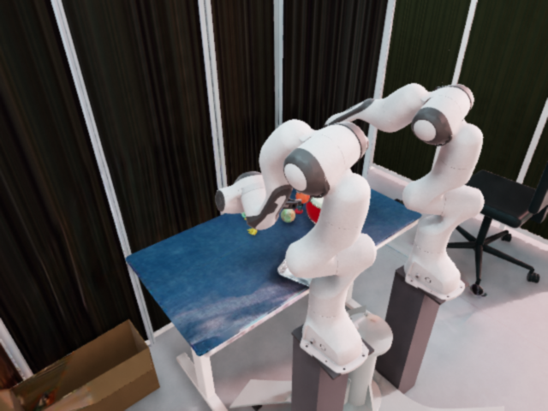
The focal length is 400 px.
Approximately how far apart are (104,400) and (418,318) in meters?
1.36

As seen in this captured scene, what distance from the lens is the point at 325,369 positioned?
1.19m

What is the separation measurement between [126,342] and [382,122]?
5.135ft

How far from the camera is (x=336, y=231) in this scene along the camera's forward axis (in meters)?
0.96

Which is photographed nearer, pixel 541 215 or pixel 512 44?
pixel 541 215

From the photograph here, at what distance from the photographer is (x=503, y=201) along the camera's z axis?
2340 mm

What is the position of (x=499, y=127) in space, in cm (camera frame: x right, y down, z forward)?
(152.6, -53.0, 271.8)

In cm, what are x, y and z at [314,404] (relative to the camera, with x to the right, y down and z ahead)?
(14.0, 68.4, 138.1)

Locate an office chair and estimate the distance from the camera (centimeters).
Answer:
[500,205], 230.3 centimeters

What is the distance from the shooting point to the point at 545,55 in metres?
2.36

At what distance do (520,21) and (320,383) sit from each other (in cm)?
240.9

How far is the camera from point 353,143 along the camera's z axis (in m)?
0.90

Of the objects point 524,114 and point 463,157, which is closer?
point 463,157

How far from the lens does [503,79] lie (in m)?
2.60

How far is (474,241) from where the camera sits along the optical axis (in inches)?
103.62

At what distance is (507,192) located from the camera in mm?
2426

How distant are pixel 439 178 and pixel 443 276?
387 mm

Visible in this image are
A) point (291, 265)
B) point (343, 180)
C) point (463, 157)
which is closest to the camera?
point (343, 180)
